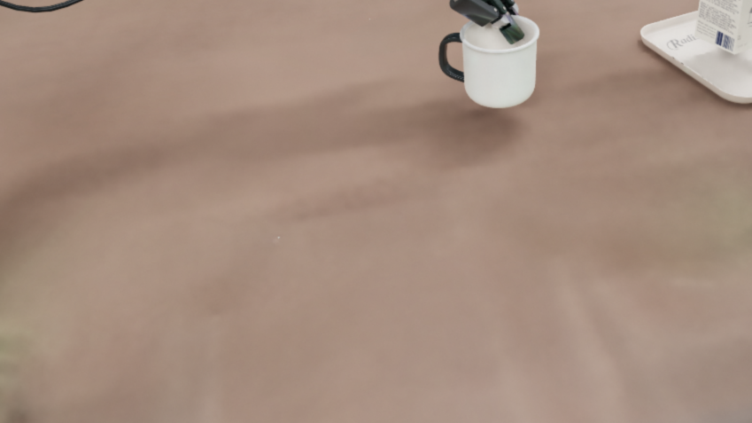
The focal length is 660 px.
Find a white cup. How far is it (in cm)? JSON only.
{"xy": [504, 72], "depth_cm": 78.5}
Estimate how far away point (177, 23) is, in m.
1.175
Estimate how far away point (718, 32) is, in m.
0.902
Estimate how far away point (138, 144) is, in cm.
89.4
